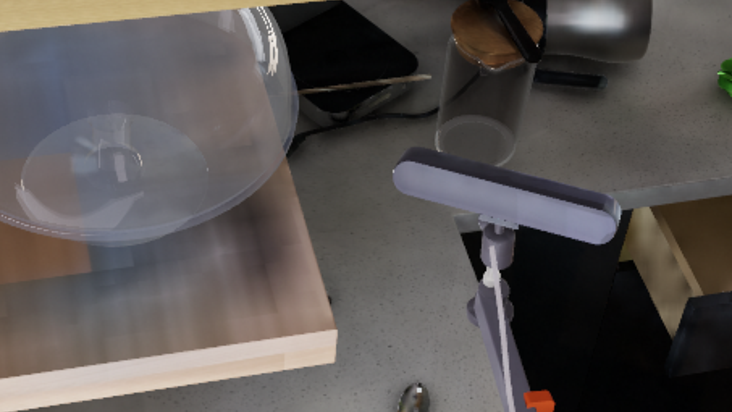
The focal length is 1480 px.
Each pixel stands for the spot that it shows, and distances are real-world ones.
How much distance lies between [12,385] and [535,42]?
95.7 centimetres

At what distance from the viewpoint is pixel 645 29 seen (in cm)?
201.8

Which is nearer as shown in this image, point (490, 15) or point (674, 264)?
point (490, 15)

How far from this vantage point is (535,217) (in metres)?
1.122

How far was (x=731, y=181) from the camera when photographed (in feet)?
6.509

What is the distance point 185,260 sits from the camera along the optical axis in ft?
3.640

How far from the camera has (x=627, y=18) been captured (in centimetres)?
200.8

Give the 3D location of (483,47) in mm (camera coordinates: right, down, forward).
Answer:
(142, -190, 1797)

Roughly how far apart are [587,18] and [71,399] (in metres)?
1.155

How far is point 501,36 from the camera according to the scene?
1.814 meters

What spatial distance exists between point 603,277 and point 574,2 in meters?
0.389

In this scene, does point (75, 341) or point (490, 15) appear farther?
point (490, 15)

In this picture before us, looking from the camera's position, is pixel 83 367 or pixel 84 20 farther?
pixel 83 367

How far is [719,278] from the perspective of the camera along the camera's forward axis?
207.8 cm

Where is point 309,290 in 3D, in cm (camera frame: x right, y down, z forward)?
(-4.2, 6.2, 110.0)

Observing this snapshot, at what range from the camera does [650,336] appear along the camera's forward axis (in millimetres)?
2240

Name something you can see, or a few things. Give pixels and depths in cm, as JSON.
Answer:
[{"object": "glass pitcher", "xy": [493, 125], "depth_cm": 187.8}, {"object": "black power cord", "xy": [301, 136], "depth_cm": 194.4}, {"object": "steel pitcher", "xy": [574, 8], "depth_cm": 201.7}]

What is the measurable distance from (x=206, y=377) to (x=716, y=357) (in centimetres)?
106.4
